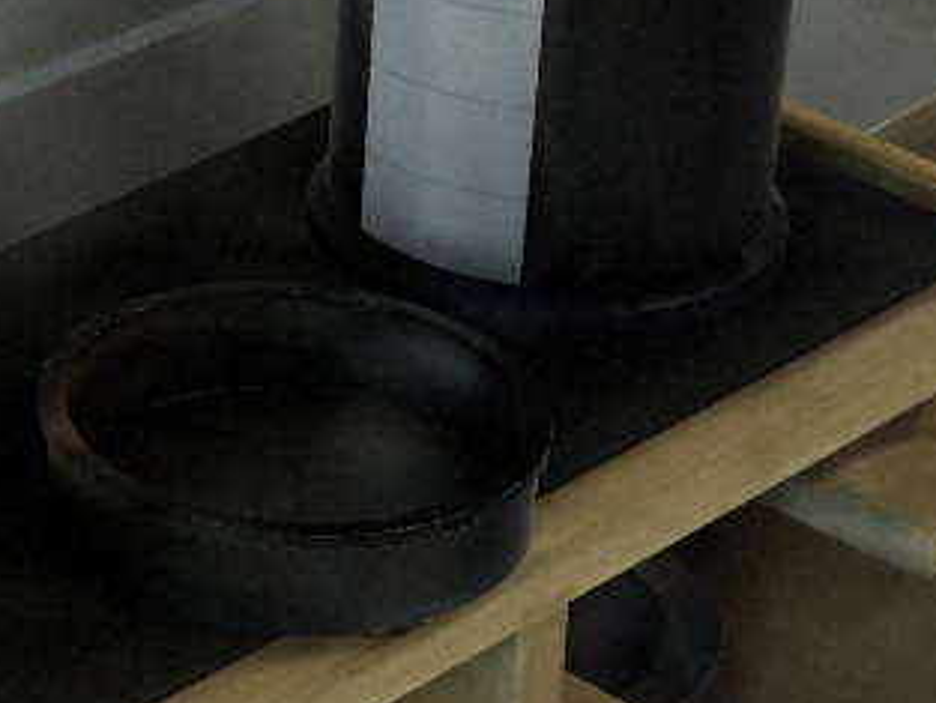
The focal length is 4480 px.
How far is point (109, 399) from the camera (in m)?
0.64
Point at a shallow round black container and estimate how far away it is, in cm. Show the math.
Pixel: (246, 450)
Edges: (47, 459), (547, 459)
Span in the image = 547 - 47 = 500 px
True span ≈ 6.8 cm
Depth = focal length * true span / span in the image = 4480 * 6.8 / 500 = 60.9 cm
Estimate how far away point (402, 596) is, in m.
0.60
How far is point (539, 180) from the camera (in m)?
0.66
